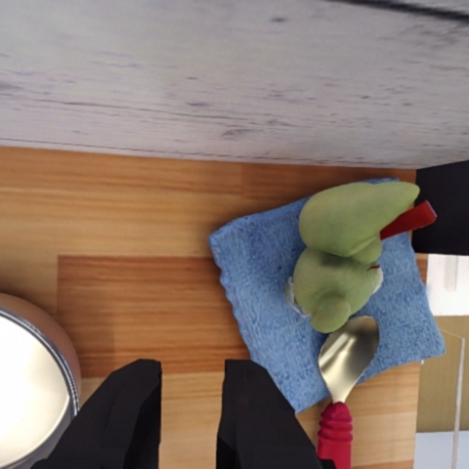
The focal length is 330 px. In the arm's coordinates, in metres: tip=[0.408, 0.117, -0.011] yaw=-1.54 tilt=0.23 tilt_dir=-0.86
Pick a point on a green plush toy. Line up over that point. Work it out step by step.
Green plush toy: pixel (341, 226)
Going straight down, the gripper lands at: (173, 316)
Offset right in the image ≈ 0.056 m
Offset up in the image ≈ 0.046 m
Image right, in the arm's axes = (cos(yaw), sin(yaw)) = (cos(-1.54), sin(-1.54)) = (0.031, -1.000)
Image up, in the arm's axes = (-sin(yaw), cos(yaw)) = (1.000, 0.031)
Move = offset right × image right + offset up × image up = 0.056 × (0.031, -1.000) + 0.046 × (1.000, 0.031) = (0.048, -0.055) m
Target = tip + move = (0.408, 0.117) + (0.048, -0.055) = (0.456, 0.062) m
Length of the move = √(0.048² + (-0.055)²) = 0.073 m
Lined up before moving (within 0.02 m)? 0.073 ≥ 0.02, so no
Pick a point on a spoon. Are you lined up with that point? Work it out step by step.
Spoon: pixel (339, 373)
Going straight down, the gripper lands at: (173, 316)
Offset right in the image ≈ 0.085 m
Offset up in the image ≈ -0.032 m
Image right, in the arm's axes = (cos(yaw), sin(yaw)) = (cos(-1.54), sin(-1.54)) = (0.031, -1.000)
Image up, in the arm's axes = (-sin(yaw), cos(yaw)) = (1.000, 0.031)
Move = offset right × image right + offset up × image up = 0.085 × (0.031, -1.000) + (-0.032) × (1.000, 0.031) = (-0.029, -0.086) m
Target = tip + move = (0.408, 0.117) + (-0.029, -0.086) = (0.379, 0.031) m
Length of the move = √((-0.029)² + (-0.086)²) = 0.091 m
Lined up (within 0.02 m)? 0.091 ≥ 0.02, so no
